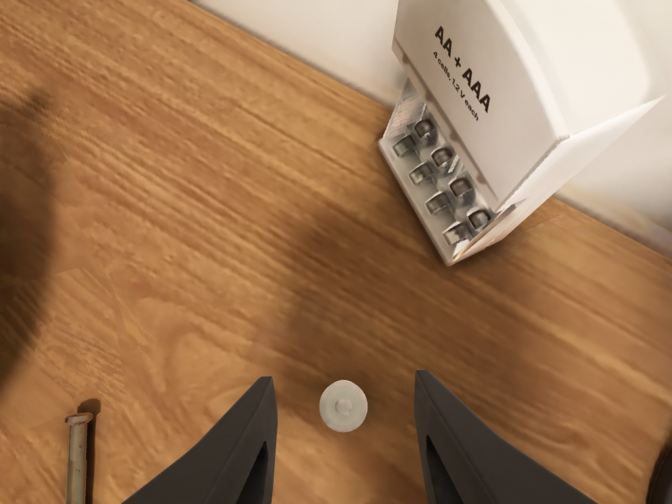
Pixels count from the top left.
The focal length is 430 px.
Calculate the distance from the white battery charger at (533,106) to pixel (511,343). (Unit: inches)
4.5 inches
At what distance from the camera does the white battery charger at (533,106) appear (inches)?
3.6 inches
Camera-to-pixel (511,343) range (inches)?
7.0 inches
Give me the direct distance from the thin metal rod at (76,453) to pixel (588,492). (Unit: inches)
7.6 inches
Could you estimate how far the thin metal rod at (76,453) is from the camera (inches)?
6.4 inches
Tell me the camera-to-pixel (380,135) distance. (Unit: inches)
8.1 inches
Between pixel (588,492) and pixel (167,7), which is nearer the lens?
pixel (588,492)
